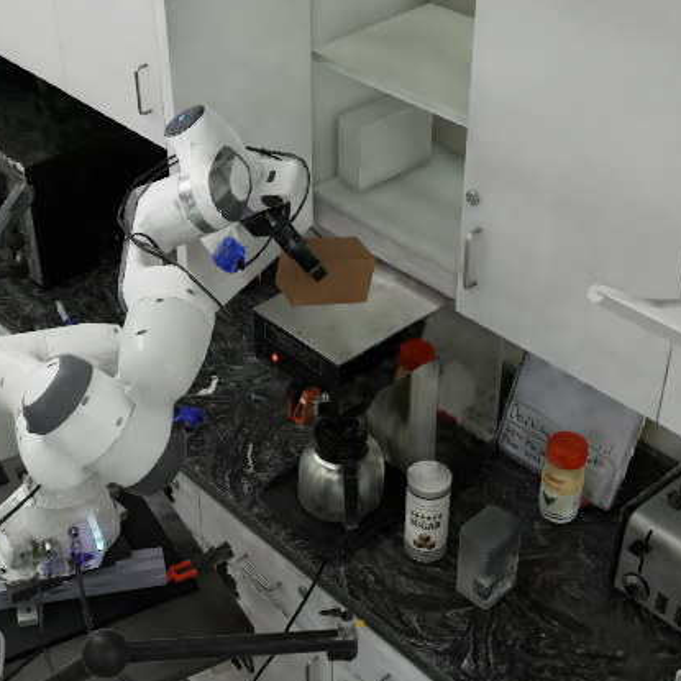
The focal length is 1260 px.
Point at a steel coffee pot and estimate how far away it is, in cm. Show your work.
Pixel: (333, 481)
Opposite edges: (298, 473), (383, 473)
Size in pixels = 383 − 298 = 85 px
True size ≈ 15.7 cm
Distance from the camera = focal length × true size / size in pixels = 1260 × 15.7 / 85 = 232.7 cm
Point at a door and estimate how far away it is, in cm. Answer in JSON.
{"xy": [22, 36], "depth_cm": 294.5}
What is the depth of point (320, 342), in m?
2.085
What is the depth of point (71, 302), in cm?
301.1
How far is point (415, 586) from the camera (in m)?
2.234
